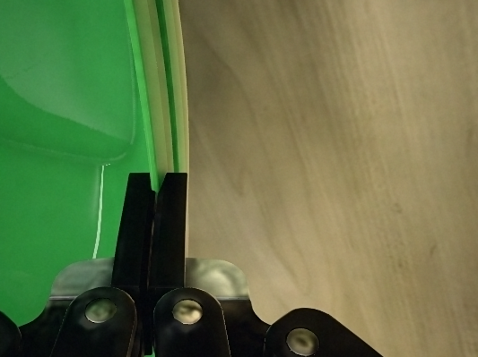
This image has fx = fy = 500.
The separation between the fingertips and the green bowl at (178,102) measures 2.6 cm.
